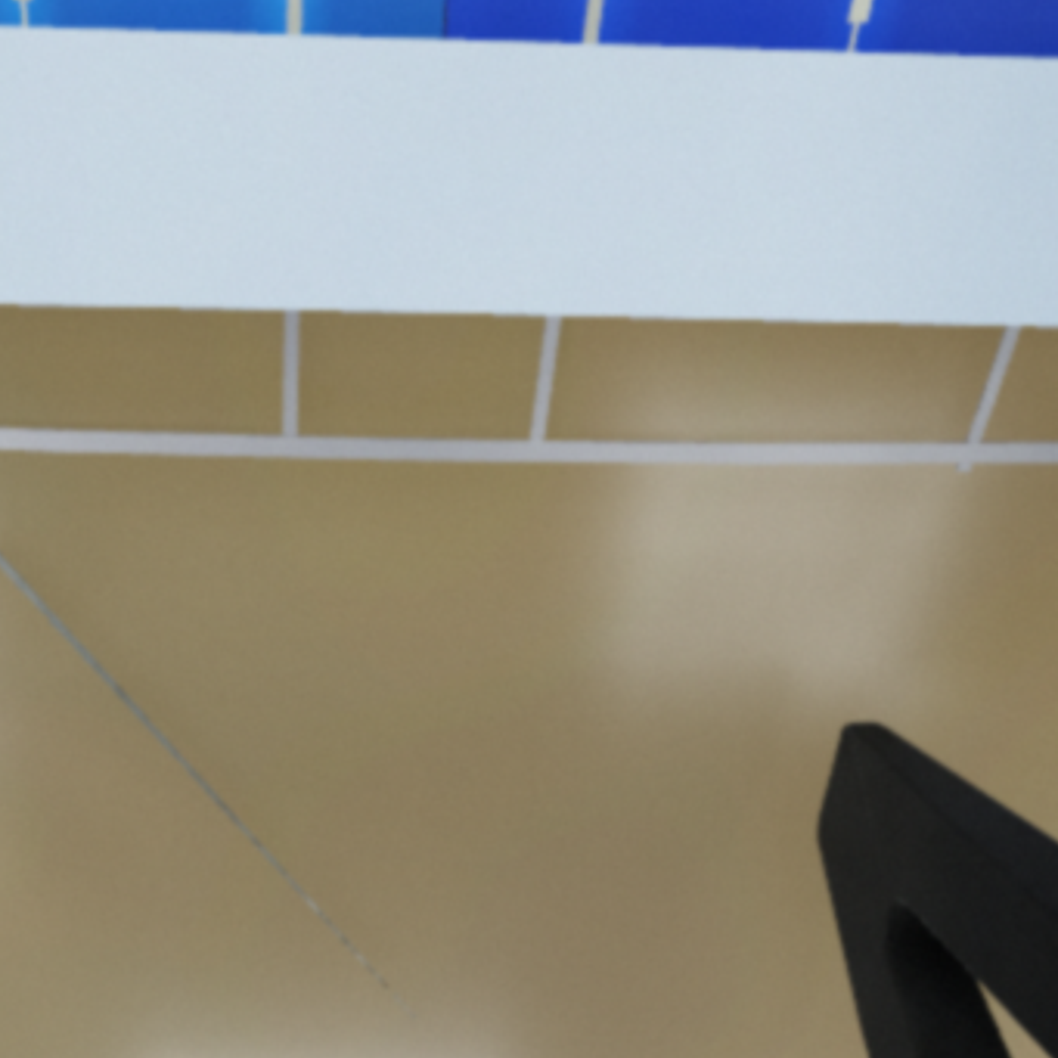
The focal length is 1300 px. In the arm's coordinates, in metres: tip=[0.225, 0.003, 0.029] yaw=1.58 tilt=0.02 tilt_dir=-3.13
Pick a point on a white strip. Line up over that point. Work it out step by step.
White strip: pixel (547, 203)
Spot straight below the gripper: (357, 704)
Gap right in the picture ≈ 0.013 m
Gap up in the picture ≈ 0.050 m
Picture right, in the arm's axes = (cos(yaw), sin(yaw)) = (cos(1.58), sin(1.58)) = (-0.009, 1.000)
Picture up, in the arm's axes = (-sin(yaw), cos(yaw)) = (-1.000, -0.009)
Move = gap right × picture right + gap up × picture up = 0.013 × (-0.009, 1.000) + 0.050 × (-1.000, -0.009) = (-0.050, 0.013) m
Target = tip + move = (0.225, 0.003) + (-0.050, 0.013) = (0.175, 0.016) m
Length of the move = √((-0.050)² + 0.013²) = 0.052 m
Lined up before moving (within 0.02 m)? 0.052 ≥ 0.02, so no
